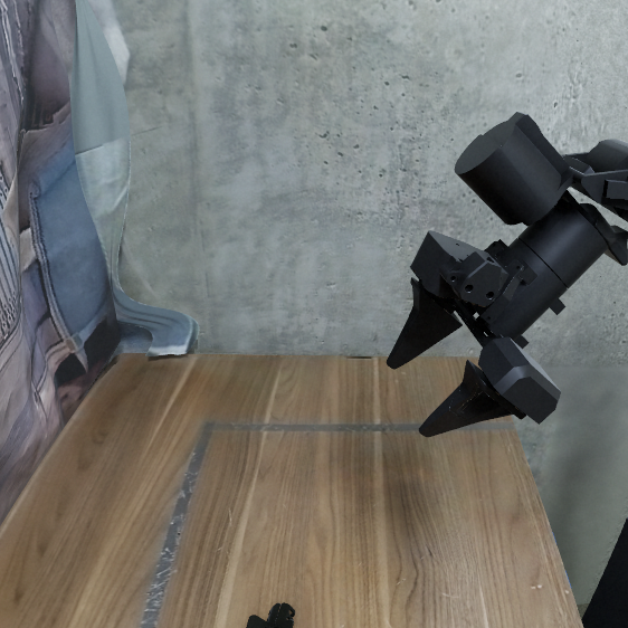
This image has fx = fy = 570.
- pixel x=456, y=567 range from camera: 59.8 centimetres
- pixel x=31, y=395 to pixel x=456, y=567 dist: 60.6 centimetres
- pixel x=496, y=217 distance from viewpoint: 93.2 centimetres
